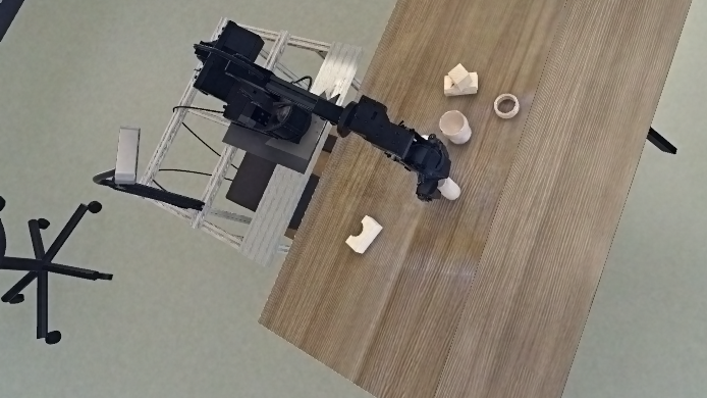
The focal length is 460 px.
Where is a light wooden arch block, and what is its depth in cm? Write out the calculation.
Location: (365, 237)
Endpoints: (353, 248), (375, 220)
Size in pixels = √((375 - 353)² + (248 - 220)²) = 36 px
Physical size ≈ 6.4 cm
Distance = focal length · physical size / size in pixels = 460 · 6.4 / 36 = 81.8 cm
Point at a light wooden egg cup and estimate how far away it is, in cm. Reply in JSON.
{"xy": [448, 121], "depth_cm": 82.5}
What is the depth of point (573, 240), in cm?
59.9
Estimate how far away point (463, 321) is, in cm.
62.1
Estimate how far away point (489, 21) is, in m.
0.896
